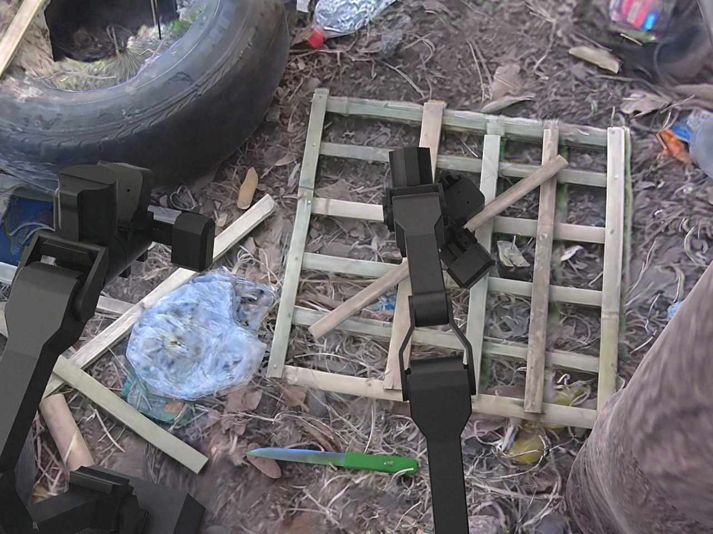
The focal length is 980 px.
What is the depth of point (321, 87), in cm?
165.5
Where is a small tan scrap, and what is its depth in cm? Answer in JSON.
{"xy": [242, 198], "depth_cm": 158.9}
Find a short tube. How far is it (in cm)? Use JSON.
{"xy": [66, 440], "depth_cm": 143.5}
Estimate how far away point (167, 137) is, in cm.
147.2
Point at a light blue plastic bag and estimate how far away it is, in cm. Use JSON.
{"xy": [221, 348], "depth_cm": 146.4}
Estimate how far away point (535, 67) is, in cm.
168.0
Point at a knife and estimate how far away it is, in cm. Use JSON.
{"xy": [347, 459], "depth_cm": 139.9}
